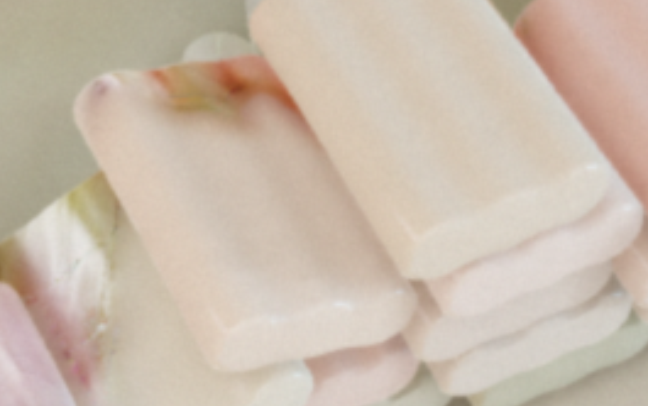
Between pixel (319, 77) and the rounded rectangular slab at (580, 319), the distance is 0.164 metres.
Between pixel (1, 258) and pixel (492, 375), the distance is 0.232 metres.
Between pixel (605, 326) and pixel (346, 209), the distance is 0.139 metres.
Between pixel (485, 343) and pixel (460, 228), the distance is 0.092 metres.
